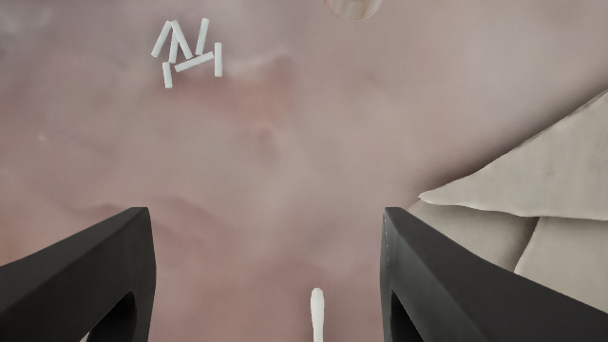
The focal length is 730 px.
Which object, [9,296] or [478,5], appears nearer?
[9,296]

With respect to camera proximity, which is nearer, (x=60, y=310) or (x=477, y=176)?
(x=60, y=310)

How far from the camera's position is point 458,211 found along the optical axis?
23.2 cm

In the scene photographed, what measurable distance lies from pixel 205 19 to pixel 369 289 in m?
0.101

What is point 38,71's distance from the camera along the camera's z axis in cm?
23.5

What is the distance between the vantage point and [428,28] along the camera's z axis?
23.9 cm

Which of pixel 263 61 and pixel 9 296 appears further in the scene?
pixel 263 61

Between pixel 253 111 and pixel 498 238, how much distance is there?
0.288ft

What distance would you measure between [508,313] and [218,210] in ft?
0.572

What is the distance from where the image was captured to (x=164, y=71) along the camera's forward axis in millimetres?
233

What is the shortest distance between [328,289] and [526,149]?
2.97 inches

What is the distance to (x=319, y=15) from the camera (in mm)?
238

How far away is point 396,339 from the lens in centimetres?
10.5

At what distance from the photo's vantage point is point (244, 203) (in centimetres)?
23.3

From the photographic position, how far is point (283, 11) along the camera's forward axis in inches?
9.38

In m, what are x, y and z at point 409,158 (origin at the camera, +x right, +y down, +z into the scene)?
(0.034, -0.004, 0.235)

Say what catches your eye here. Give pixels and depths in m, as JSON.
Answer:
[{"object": "small white stick", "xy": [190, 65], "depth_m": 0.234}]

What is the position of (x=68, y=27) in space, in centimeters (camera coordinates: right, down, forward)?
(-7.6, -4.6, 23.6)
